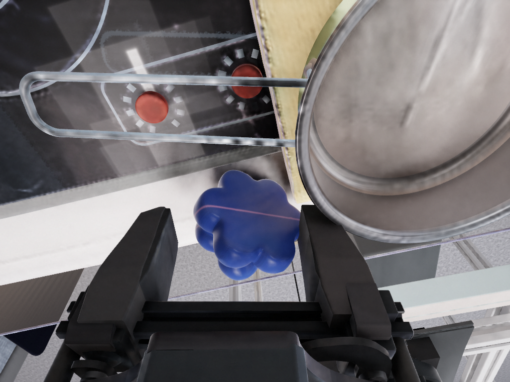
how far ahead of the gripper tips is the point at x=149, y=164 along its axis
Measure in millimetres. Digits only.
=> 20
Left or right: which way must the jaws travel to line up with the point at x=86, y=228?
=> left
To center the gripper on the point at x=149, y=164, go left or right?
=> left
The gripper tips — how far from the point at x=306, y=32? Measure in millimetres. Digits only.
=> 76
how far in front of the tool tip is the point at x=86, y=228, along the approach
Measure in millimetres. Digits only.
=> 21
